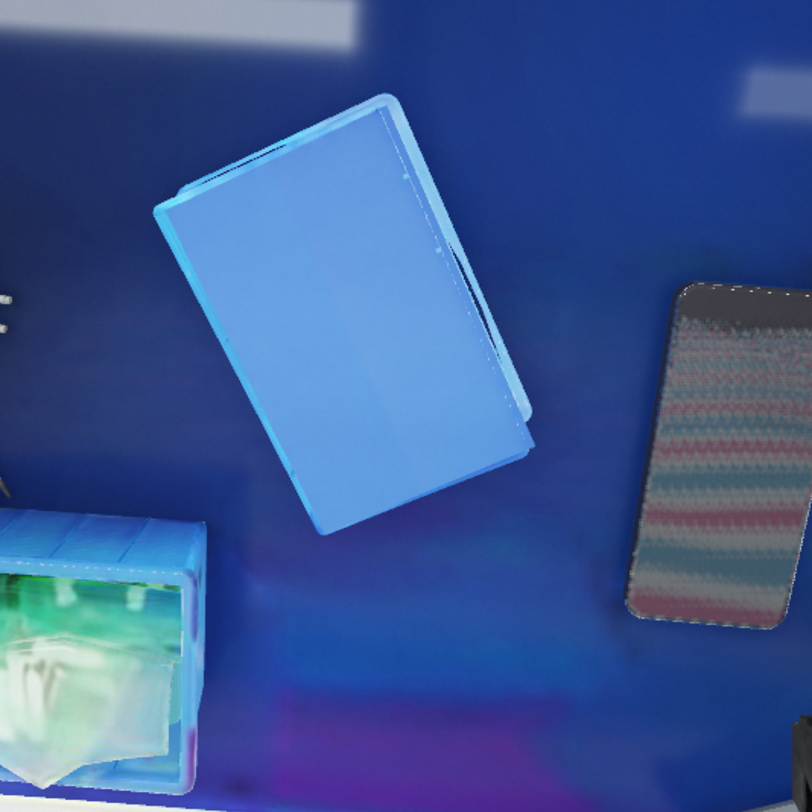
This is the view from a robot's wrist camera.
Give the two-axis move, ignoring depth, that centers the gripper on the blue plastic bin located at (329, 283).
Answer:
Left 1.3 centimetres, up 7.2 centimetres
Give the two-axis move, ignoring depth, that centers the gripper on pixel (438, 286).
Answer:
Right 2.5 centimetres, up 7.1 centimetres
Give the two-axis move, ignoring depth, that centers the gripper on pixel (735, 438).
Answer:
Right 15.4 centimetres, up 1.4 centimetres
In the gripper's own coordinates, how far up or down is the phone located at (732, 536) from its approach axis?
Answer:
Down 2.8 centimetres
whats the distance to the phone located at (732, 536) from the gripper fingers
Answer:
About 27.5 centimetres
